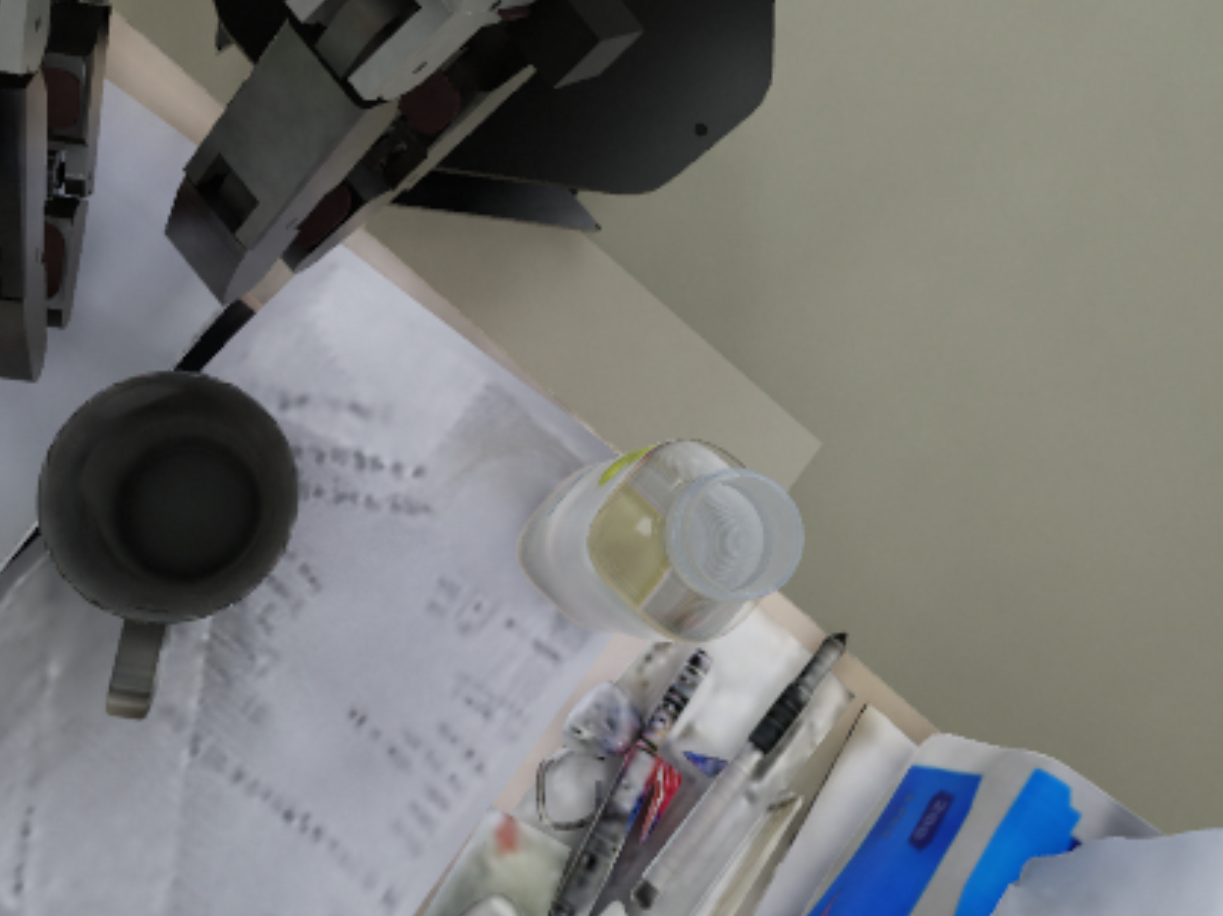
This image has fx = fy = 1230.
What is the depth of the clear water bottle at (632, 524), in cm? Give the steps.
Real size ≈ 6.7 cm
Edges: (624, 453), (645, 638)
Size in the image = sqrt((645 - 624)^2 + (638 - 453)^2) = 186 px
Depth = focal length * real size / size in the image = 1230 * 6.7 / 186 = 44.3 cm
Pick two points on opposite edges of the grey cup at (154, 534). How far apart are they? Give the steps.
Real size ≈ 8.1 cm
Edges: (51, 445), (235, 603)
Size in the image = sqrt((235 - 51)^2 + (603 - 445)^2) = 243 px
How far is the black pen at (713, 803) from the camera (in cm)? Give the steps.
Real size ≈ 15.0 cm
Edges: (636, 905), (845, 631)
Size in the image = sqrt((845 - 636)^2 + (905 - 631)^2) = 345 px
Depth = focal length * real size / size in the image = 1230 * 15.0 / 345 = 53.5 cm
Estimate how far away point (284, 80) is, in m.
0.364
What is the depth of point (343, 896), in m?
0.498
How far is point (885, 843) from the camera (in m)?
0.509
